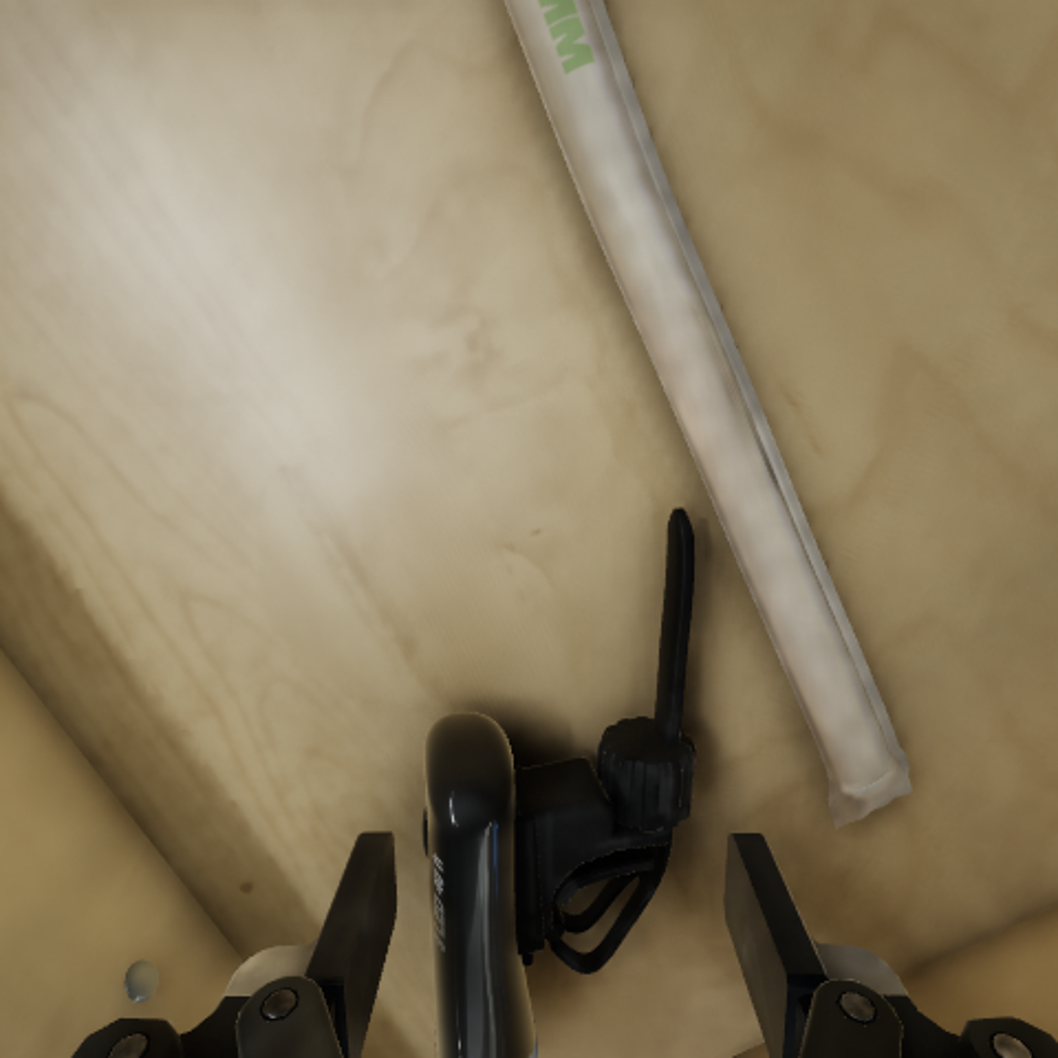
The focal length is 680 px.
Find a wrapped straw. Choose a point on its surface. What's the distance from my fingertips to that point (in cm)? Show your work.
Where the fingertips would meet: pixel (559, 845), depth: about 15.2 cm
Wrapped straw: pixel (794, 569), depth: about 14.1 cm
Forward = object depth - fingertip depth = 14.1 - 15.2 = -1.1 cm
Right of the fingertips: about 4.9 cm
Down from the fingertips: about -6.3 cm
Distance = sqrt(forward^2 + right^2 + down^2) = sqrt((-1.1)^2 + 4.9^2 + (-6.3)^2) = 8.1 cm
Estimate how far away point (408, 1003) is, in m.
0.177
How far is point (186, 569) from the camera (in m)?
0.154
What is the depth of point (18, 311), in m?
0.143
